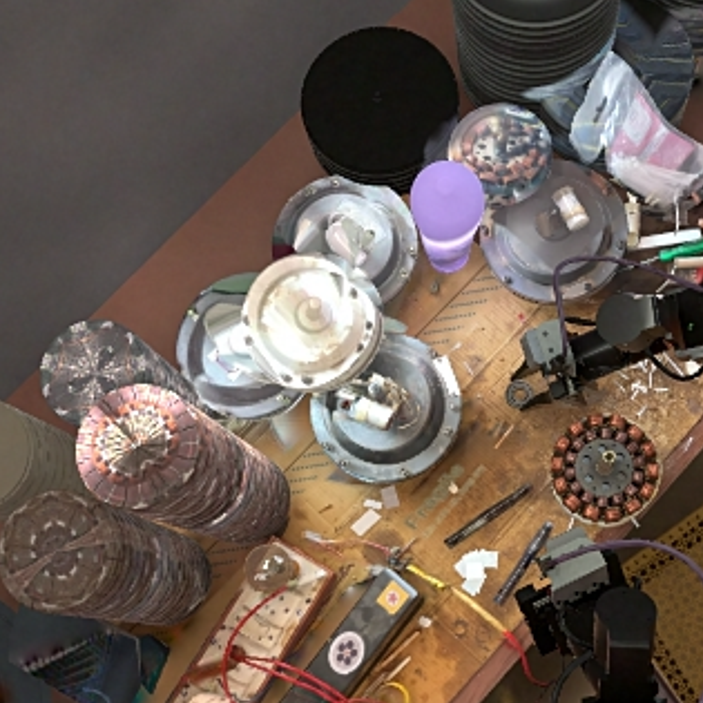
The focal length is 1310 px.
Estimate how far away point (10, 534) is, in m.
1.230
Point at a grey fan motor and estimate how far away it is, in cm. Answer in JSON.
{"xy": [420, 429], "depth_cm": 156.6}
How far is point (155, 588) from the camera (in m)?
1.377
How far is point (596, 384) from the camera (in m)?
1.587
